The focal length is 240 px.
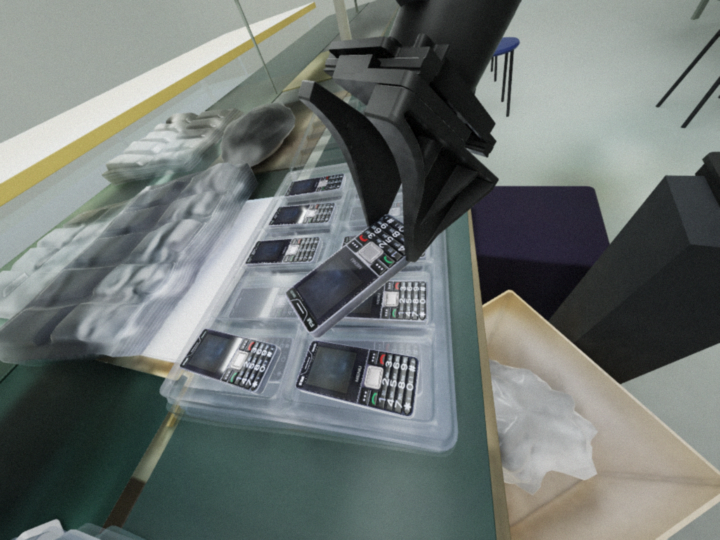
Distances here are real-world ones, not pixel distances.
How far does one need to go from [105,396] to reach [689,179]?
2.945 feet

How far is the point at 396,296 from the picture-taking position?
275mm

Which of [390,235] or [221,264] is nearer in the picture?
[390,235]

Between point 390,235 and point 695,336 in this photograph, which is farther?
point 695,336

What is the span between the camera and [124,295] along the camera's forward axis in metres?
0.383

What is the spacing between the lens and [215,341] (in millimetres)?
296

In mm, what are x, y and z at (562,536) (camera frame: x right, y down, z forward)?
(414, 544, 496)

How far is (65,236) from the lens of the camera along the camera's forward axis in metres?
0.701

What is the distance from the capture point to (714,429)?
0.701 meters

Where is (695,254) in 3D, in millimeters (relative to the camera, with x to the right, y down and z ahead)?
(408, -19, 296)

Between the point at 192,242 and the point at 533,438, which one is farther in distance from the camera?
the point at 533,438

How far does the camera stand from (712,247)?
283 millimetres

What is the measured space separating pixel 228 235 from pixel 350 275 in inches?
16.26

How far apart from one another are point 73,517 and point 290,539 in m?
0.265

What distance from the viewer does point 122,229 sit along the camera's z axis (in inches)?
20.57

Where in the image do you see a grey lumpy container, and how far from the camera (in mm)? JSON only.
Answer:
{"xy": [166, 245], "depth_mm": 420}

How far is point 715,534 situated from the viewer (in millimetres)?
599

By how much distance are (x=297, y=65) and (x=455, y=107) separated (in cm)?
183.9
